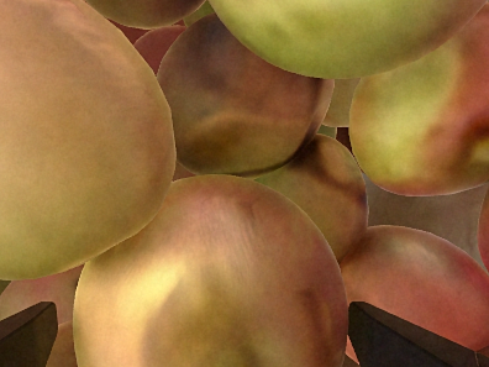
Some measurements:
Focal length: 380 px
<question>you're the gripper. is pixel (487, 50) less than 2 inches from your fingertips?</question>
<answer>no</answer>
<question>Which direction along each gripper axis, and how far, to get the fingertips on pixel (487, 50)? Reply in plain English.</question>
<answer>In the end effector's own frame, reaching pixel (487, 50) takes a move of 8.0 centimeters right, 7.7 centimeters up and 1.1 centimeters forward.</answer>
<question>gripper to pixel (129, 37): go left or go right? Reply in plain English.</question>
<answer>To reach pixel (129, 37), the hand has to go left.</answer>
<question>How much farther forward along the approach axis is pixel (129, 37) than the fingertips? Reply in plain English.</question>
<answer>In the gripper's forward direction, the gap from the tips to pixel (129, 37) measures 17.0 centimeters.</answer>
